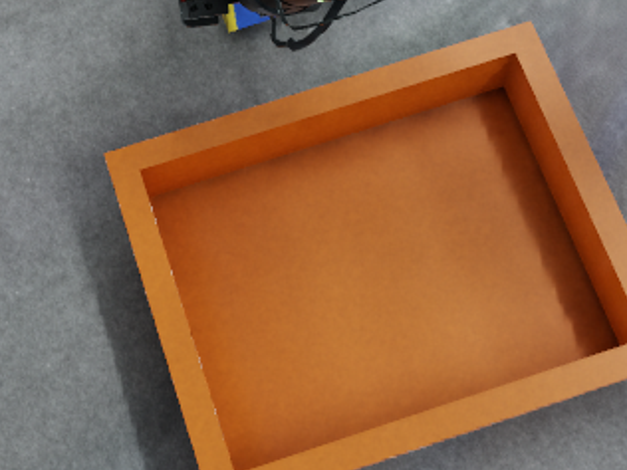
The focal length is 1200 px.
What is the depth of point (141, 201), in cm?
89.5
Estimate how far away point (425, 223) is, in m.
0.940
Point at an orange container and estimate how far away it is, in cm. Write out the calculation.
Position in the image: (475, 276)
Edges: (158, 335), (608, 185)
Size in pixels = √((608 - 158)² + (335 - 185)²) = 474 px
Physical size ≈ 34.6 cm
Distance = focal length · physical size / size in pixels = 1200 · 34.6 / 474 = 87.6 cm
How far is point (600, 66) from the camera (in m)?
0.987
